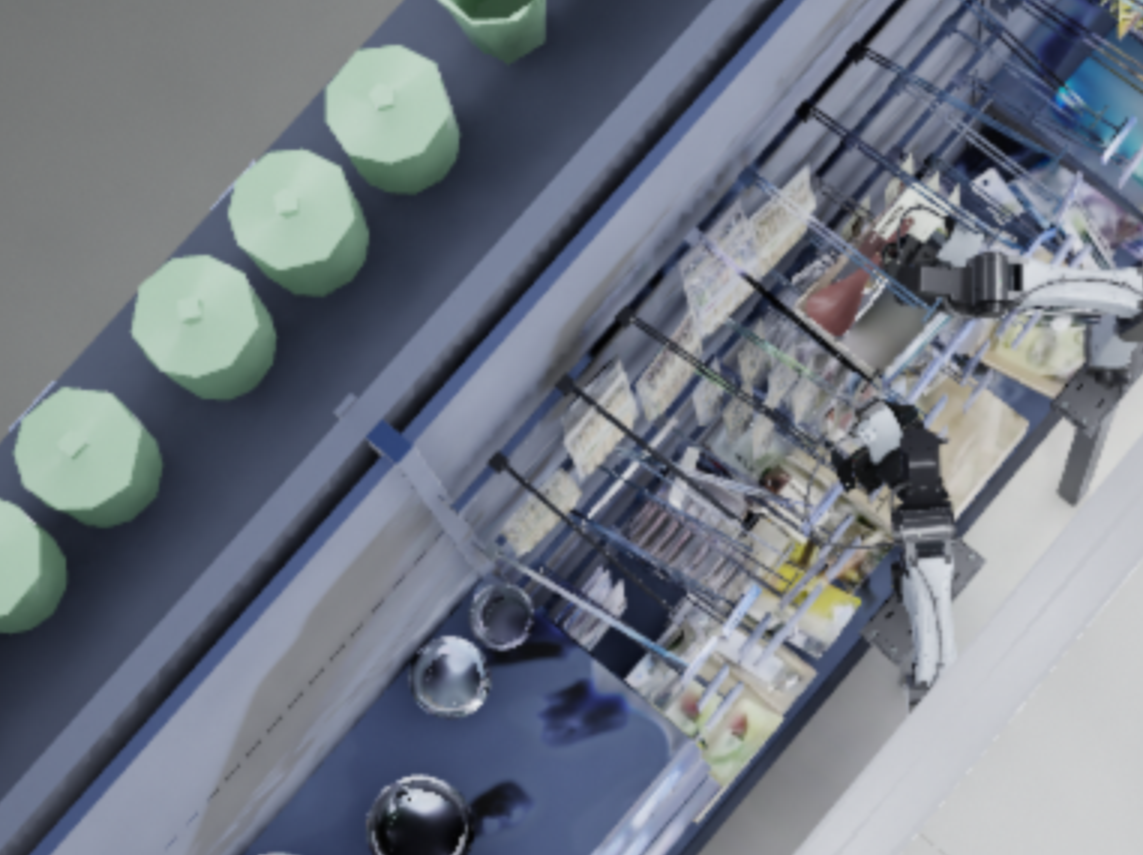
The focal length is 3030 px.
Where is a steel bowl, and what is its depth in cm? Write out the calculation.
Pixel: (448, 688)
Endpoints: (414, 660), (485, 695)
Apparent span = sqrt((485 - 414)^2 + (695 - 660)^2) = 79 px
Real span ≈ 12.3 cm
Distance from the camera = focal length * real span / apparent span = 3030 * 12.3 / 79 = 471.8 cm
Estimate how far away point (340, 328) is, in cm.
417.4
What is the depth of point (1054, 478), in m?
5.614
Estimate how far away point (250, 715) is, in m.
4.070
